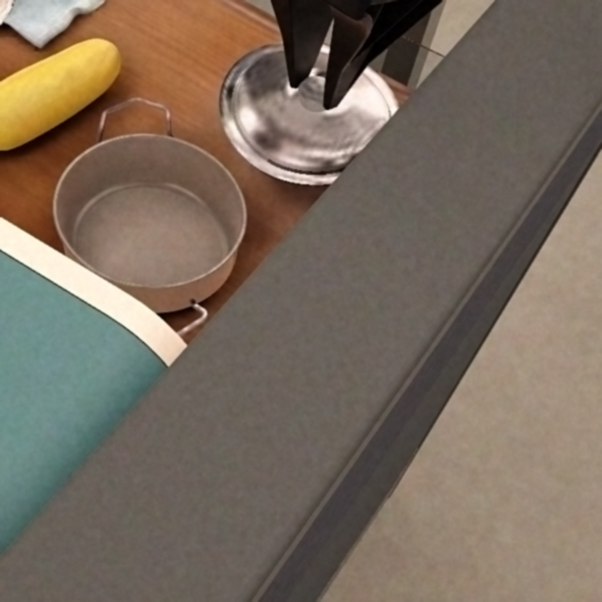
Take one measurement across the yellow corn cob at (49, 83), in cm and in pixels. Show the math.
Real size ≈ 3.1 cm
Opposite edges: (38, 62), (68, 117)
Size in pixels = √((68 − 38)² + (117 − 62)²) = 63 px
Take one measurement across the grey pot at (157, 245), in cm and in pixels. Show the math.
Real size ≈ 9.3 cm
Opposite edges: (78, 155), (234, 264)
Size in pixels = √((234 − 78)² + (264 − 155)²) = 190 px
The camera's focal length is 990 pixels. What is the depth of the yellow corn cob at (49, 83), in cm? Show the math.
Distance from the camera = focal length × real size ÷ size in pixels = 990 × 3.1 ÷ 63 = 48.7 cm
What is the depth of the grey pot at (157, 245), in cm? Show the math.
Distance from the camera = focal length × real size ÷ size in pixels = 990 × 9.3 ÷ 190 = 48.5 cm
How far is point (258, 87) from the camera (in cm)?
49.8
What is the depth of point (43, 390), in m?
0.28
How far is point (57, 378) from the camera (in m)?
0.28
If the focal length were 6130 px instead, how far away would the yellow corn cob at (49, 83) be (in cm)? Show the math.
Distance from the camera = focal length × real size ÷ size in pixels = 6130 × 3.1 ÷ 63 = 301.6 cm
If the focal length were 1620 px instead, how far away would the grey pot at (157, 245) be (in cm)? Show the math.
Distance from the camera = focal length × real size ÷ size in pixels = 1620 × 9.3 ÷ 190 = 79.3 cm
